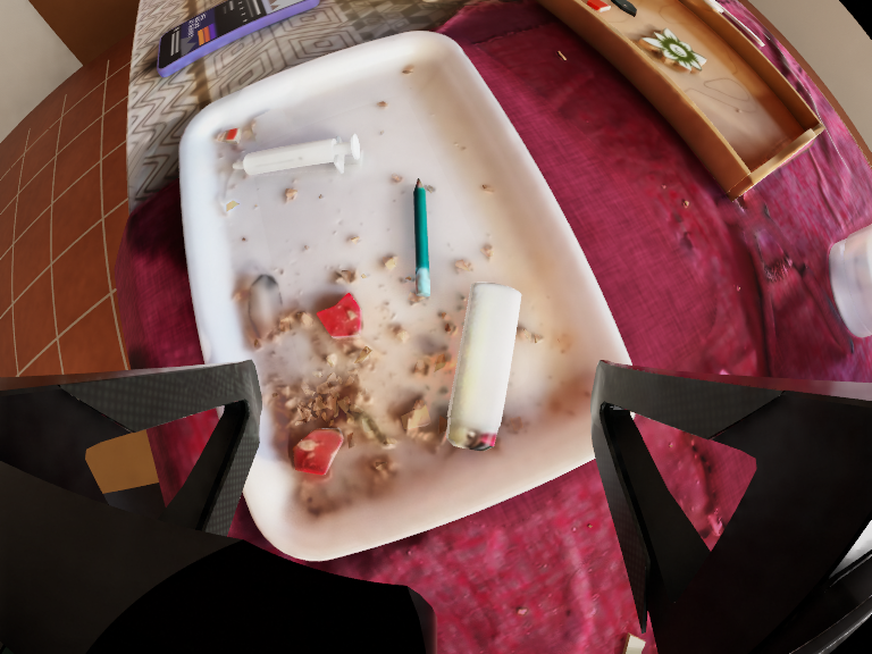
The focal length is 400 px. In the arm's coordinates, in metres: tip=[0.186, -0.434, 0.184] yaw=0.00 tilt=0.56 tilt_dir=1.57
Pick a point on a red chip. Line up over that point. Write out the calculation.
Red chip: pixel (320, 443)
Going straight down, the gripper lands at: (428, 398)
Gap right in the picture ≈ -0.051 m
Gap up in the picture ≈ -0.022 m
Picture right, in the arm's axes = (cos(yaw), sin(yaw)) = (cos(0.00), sin(0.00)) = (1.000, 0.000)
Picture up, in the arm's axes = (-sin(yaw), cos(yaw)) = (0.000, 1.000)
Move = gap right × picture right + gap up × picture up = -0.051 × (1.000, 0.000) + (-0.022) × (0.000, 1.000) = (-0.051, -0.022) m
Goal = tip + move = (0.186, -0.434) + (-0.051, -0.022) = (0.135, -0.456) m
Distance to move = √((-0.051)² + (-0.022)²) = 0.056 m
Lined up to begin with (within 0.02 m)? 0.056 ≥ 0.02, so no
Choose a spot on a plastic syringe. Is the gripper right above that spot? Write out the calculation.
Plastic syringe: pixel (286, 153)
Going straight down, the gripper lands at: (428, 398)
Gap right in the picture ≈ -0.080 m
Gap up in the picture ≈ 0.131 m
Picture right, in the arm's axes = (cos(yaw), sin(yaw)) = (cos(0.00), sin(0.00)) = (1.000, 0.000)
Picture up, in the arm's axes = (-sin(yaw), cos(yaw)) = (0.000, 1.000)
Move = gap right × picture right + gap up × picture up = -0.080 × (1.000, 0.000) + 0.131 × (0.000, 1.000) = (-0.080, 0.131) m
Goal = tip + move = (0.186, -0.434) + (-0.080, 0.131) = (0.106, -0.303) m
Distance to move = √((-0.080)² + 0.131²) = 0.153 m
Lined up (within 0.02 m)? 0.153 ≥ 0.02, so no
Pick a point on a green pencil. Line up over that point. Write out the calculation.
Green pencil: pixel (420, 285)
Going straight down, the gripper lands at: (428, 398)
Gap right in the picture ≈ -0.004 m
Gap up in the picture ≈ 0.054 m
Picture right, in the arm's axes = (cos(yaw), sin(yaw)) = (cos(0.00), sin(0.00)) = (1.000, 0.000)
Picture up, in the arm's axes = (-sin(yaw), cos(yaw)) = (0.000, 1.000)
Move = gap right × picture right + gap up × picture up = -0.004 × (1.000, 0.000) + 0.054 × (0.000, 1.000) = (-0.004, 0.054) m
Goal = tip + move = (0.186, -0.434) + (-0.004, 0.054) = (0.182, -0.380) m
Distance to move = √((-0.004)² + 0.054²) = 0.054 m
Lined up to begin with (within 0.02 m)? 0.054 ≥ 0.02, so no
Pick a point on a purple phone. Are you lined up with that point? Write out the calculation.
Purple phone: pixel (193, 31)
Going straight down, the gripper lands at: (428, 398)
Gap right in the picture ≈ -0.223 m
Gap up in the picture ≈ 0.319 m
Picture right, in the arm's axes = (cos(yaw), sin(yaw)) = (cos(0.00), sin(0.00)) = (1.000, 0.000)
Picture up, in the arm's axes = (-sin(yaw), cos(yaw)) = (0.000, 1.000)
Move = gap right × picture right + gap up × picture up = -0.223 × (1.000, 0.000) + 0.319 × (0.000, 1.000) = (-0.223, 0.319) m
Goal = tip + move = (0.186, -0.434) + (-0.223, 0.319) = (-0.037, -0.115) m
Distance to move = √((-0.223)² + 0.319²) = 0.389 m
Lined up (within 0.02 m)? 0.389 ≥ 0.02, so no
